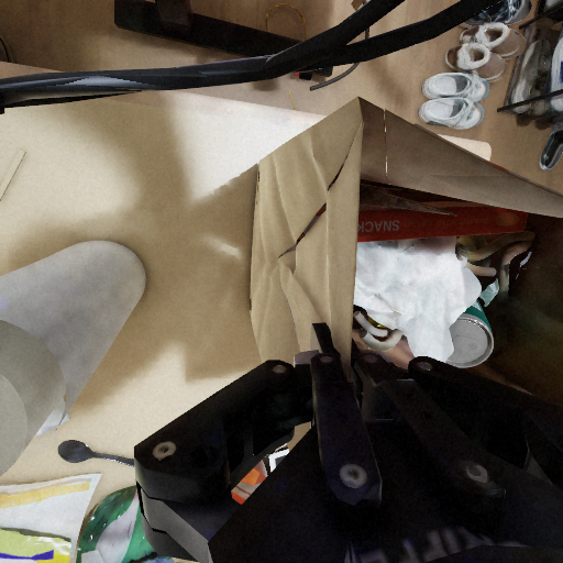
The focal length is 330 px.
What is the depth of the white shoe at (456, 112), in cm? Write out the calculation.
Real size ≈ 26.0 cm
Edge pixels: (417, 112), (483, 112)
Apparent size = 483 − 417 = 66 px
Depth = focal length × real size / apparent size = 330 × 26.0 / 66 = 130.0 cm
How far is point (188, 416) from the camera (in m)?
0.092
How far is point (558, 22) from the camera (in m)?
1.281
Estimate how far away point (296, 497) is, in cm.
7.0
